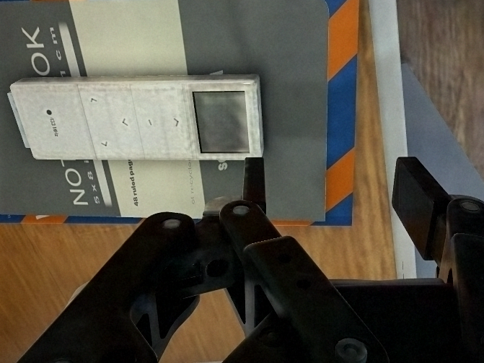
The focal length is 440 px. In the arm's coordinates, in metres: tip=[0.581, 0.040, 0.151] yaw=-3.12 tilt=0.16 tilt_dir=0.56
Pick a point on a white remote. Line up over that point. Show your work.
White remote: pixel (71, 110)
Going straight down, the gripper lands at: (326, 111)
Offset right in the picture ~ -0.133 m
Offset up in the picture ~ -0.001 m
Picture right, in the arm's axes = (cos(yaw), sin(yaw)) = (cos(-3.12), sin(-3.12)) = (-1.000, -0.022)
Picture up, in the arm's axes = (-sin(yaw), cos(yaw)) = (0.022, -1.000)
Move = offset right * picture right + offset up * picture up = -0.133 * (-1.000, -0.022) + (-0.001) * (0.022, -1.000) = (0.133, 0.004) m
Target = tip + move = (0.581, 0.040) + (0.133, 0.004) = (0.714, 0.044) m
Length of the move = sqrt(0.133**2 + 0.004**2) = 0.133 m
Lined up already (within 0.02 m)? 0.133 >= 0.02, so no
